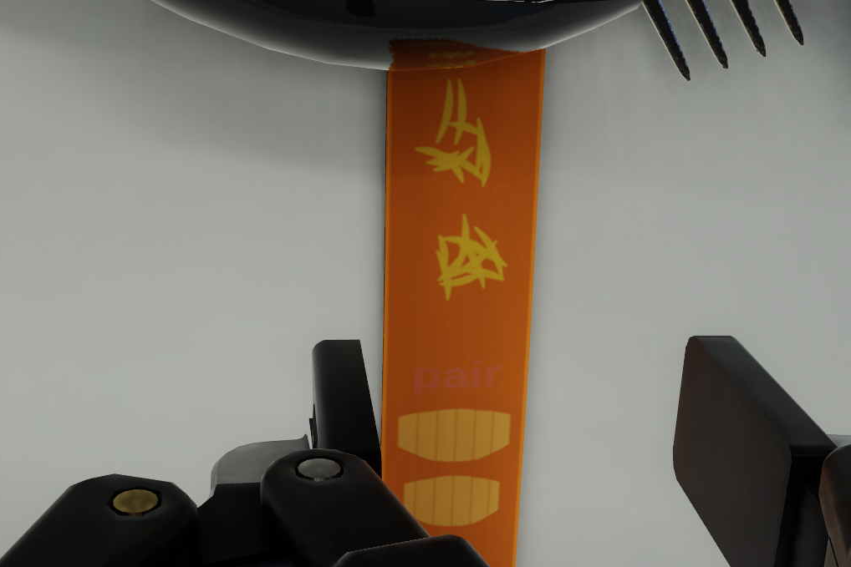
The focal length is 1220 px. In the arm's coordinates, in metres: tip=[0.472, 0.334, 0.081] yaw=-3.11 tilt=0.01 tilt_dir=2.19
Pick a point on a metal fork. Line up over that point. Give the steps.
Metal fork: pixel (670, 39)
Where the gripper would land: (468, 289)
Offset right in the picture ≈ 0.026 m
Offset up in the picture ≈ 0.046 m
Picture right, in the arm's axes = (cos(yaw), sin(yaw)) = (cos(-3.11), sin(-3.11)) = (-1.000, -0.032)
Picture up, in the arm's axes = (-sin(yaw), cos(yaw)) = (0.032, -1.000)
Move = offset right × picture right + offset up × picture up = 0.026 × (-1.000, -0.032) + 0.046 × (0.032, -1.000) = (-0.025, -0.047) m
Goal = tip + move = (0.472, 0.334) + (-0.025, -0.047) = (0.447, 0.287) m
Length of the move = √((-0.025)² + (-0.047)²) = 0.053 m
Lined up before the move (within 0.02 m)? 0.053 ≥ 0.02, so no
